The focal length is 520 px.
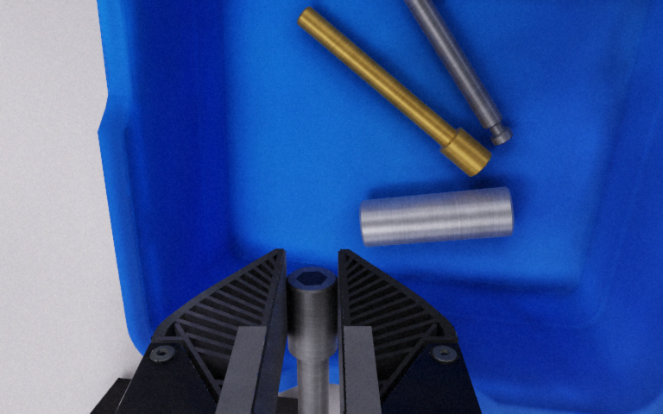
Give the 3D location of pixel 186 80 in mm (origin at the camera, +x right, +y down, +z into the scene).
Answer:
(-65, -56, 232)

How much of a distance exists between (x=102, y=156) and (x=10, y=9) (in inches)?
5.14

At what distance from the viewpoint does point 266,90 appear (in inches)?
10.33

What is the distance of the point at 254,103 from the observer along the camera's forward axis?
266 millimetres

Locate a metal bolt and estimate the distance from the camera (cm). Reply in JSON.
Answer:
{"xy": [312, 296], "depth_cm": 14.4}

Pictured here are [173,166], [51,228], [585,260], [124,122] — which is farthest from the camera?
[51,228]

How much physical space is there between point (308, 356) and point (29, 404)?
32.4cm

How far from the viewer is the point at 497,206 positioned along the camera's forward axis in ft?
0.79

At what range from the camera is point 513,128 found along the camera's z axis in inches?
9.86

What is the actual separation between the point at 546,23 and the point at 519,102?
0.04 meters

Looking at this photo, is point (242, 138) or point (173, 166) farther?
point (242, 138)

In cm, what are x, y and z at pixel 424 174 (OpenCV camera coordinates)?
(4.7, -1.6, 26.5)

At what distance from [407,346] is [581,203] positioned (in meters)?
0.19

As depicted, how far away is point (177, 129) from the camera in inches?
9.11

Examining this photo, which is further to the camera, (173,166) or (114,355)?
(114,355)

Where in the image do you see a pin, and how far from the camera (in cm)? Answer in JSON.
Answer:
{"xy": [344, 50], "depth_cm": 23.8}

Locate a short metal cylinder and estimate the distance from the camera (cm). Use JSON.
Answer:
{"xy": [470, 212], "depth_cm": 24.4}

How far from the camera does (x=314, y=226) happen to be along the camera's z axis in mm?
286

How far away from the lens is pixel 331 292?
0.15m

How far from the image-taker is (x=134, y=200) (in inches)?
8.35
